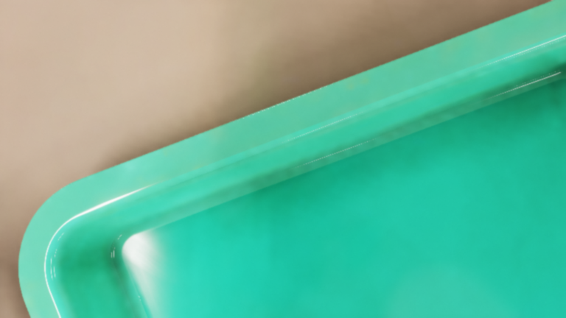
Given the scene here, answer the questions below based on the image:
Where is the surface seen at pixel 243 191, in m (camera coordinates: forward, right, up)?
(0.212, -0.017, -0.014)

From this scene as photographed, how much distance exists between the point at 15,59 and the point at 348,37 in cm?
14.2

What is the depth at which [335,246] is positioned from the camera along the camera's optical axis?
0.696 ft

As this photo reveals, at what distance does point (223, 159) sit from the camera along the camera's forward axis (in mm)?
181

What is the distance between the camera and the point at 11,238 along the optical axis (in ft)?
0.718

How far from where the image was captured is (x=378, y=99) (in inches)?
7.03

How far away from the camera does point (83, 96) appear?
0.703ft

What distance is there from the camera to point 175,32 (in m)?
0.212

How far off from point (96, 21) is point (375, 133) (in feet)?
0.415

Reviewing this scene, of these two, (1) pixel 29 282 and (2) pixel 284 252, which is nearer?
(1) pixel 29 282

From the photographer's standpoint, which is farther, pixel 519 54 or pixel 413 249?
pixel 413 249

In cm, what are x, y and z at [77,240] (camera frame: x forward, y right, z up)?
(19.3, -7.9, -3.1)

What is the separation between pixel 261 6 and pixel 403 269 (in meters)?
0.126

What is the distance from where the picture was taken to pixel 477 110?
8.17 inches

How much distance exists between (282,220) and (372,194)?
0.039 metres

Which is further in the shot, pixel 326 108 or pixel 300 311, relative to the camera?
pixel 300 311

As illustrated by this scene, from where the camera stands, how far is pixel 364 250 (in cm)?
21.2

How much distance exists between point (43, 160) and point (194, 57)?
0.260 feet

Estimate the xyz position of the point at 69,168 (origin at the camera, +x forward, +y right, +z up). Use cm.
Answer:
(21.6, -9.2, -0.4)

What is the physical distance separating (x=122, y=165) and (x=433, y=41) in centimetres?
13.4

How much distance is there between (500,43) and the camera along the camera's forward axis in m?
0.176
